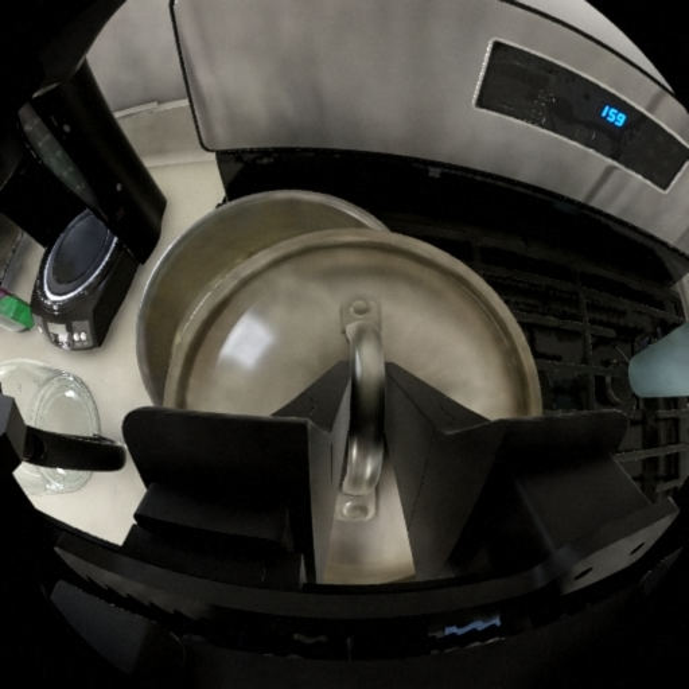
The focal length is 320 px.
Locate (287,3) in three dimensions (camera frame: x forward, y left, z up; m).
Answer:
(0.130, 0.041, 0.243)

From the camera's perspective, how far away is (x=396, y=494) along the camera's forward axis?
127 mm

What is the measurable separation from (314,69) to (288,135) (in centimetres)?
7.0

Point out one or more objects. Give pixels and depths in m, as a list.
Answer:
- stove grate [541, 252]: 0.325 m

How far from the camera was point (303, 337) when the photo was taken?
14.6cm

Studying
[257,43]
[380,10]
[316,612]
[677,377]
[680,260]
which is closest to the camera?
[316,612]

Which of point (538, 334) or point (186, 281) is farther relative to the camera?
point (538, 334)

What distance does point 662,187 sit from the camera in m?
0.194

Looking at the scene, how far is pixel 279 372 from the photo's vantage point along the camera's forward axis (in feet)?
0.461

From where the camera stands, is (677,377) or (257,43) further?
(677,377)

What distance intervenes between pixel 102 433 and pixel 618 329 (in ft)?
2.339

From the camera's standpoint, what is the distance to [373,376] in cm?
9.7

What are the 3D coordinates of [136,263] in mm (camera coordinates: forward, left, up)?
(334, 262, 103)

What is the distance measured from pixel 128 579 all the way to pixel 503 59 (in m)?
0.314

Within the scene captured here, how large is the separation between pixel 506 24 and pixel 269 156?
258mm

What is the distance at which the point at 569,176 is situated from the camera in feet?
0.758

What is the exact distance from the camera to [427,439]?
0.211ft

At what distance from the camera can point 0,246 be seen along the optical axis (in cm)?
27.5
